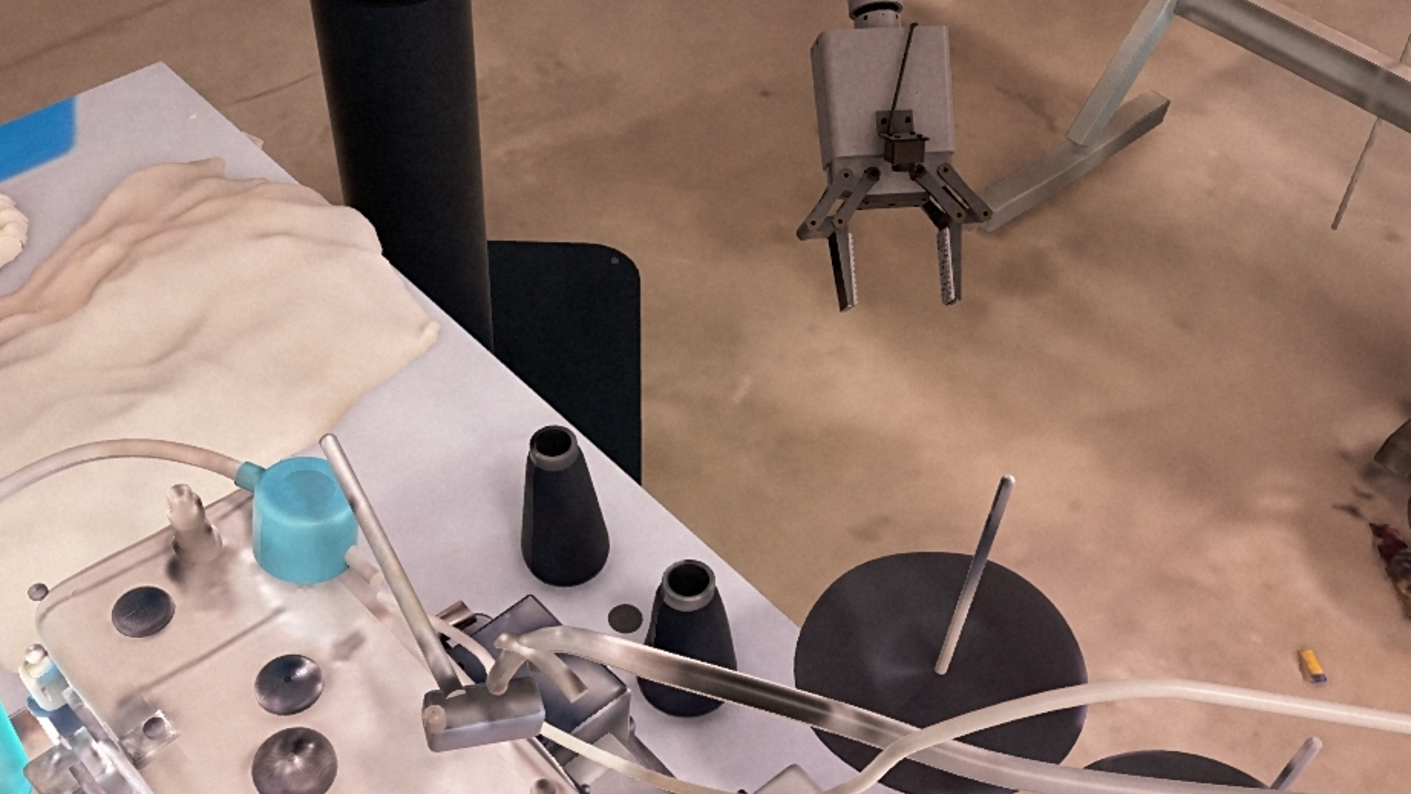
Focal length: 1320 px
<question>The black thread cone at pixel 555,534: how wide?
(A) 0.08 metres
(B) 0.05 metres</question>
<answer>B</answer>
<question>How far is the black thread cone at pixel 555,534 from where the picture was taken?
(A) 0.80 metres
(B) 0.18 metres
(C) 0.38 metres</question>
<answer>A</answer>
